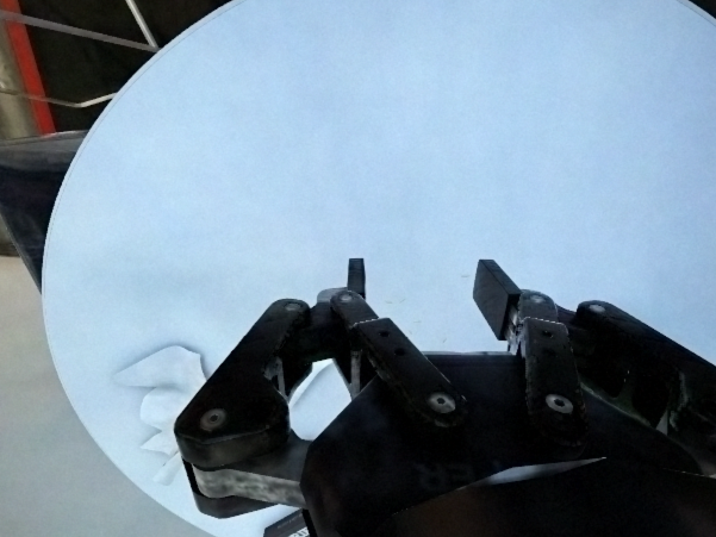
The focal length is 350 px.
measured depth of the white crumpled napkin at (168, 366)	35 cm
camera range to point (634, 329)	11 cm
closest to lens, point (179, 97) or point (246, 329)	Point (179, 97)
